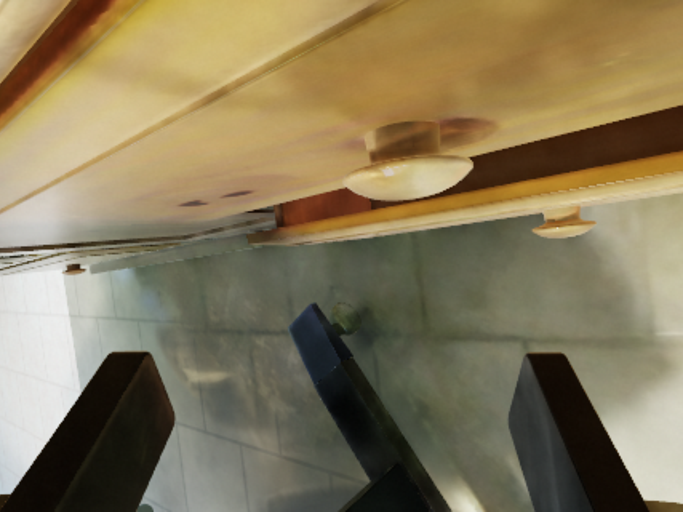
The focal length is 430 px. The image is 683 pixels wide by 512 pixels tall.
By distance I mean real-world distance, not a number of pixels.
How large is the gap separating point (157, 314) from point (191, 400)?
0.261m

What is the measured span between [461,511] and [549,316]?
363 mm

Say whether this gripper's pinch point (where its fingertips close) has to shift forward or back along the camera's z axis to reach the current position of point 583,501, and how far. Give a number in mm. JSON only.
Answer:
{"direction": "back", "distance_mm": 36}

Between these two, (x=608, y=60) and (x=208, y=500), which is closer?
(x=608, y=60)

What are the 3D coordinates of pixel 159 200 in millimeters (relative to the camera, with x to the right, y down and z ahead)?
(-96, -29, 235)

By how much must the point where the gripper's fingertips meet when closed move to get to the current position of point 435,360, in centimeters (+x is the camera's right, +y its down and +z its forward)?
(15.4, 14.8, 60.1)

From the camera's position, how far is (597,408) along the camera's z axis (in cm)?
54.7

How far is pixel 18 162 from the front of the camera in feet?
0.515

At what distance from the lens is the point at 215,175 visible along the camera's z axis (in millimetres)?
188

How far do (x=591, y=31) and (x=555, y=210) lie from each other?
25.6 centimetres

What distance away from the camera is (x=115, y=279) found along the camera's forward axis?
140.2 cm

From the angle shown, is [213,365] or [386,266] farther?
[213,365]

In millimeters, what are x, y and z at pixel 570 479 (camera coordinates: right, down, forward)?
(33, 32, 61)

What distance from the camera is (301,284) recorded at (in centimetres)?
87.5

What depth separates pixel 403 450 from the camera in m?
0.608

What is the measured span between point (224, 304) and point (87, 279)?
774 mm

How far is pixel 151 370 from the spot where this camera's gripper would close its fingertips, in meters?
0.037

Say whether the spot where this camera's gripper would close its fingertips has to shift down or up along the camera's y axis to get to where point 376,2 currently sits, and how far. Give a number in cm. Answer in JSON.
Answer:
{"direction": "up", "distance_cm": 6.6}

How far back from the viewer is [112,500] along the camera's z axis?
0.071 meters

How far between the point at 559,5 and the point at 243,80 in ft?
0.217

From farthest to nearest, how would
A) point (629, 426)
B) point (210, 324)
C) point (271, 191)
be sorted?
point (210, 324) → point (629, 426) → point (271, 191)

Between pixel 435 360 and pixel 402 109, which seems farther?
pixel 435 360

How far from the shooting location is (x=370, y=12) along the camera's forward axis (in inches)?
3.00

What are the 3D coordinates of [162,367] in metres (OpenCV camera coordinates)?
(-0.510, 0.318, 1.271)

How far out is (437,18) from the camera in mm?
78

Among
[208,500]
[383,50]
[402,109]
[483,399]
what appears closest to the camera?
[383,50]

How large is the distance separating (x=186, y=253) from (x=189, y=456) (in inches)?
24.13
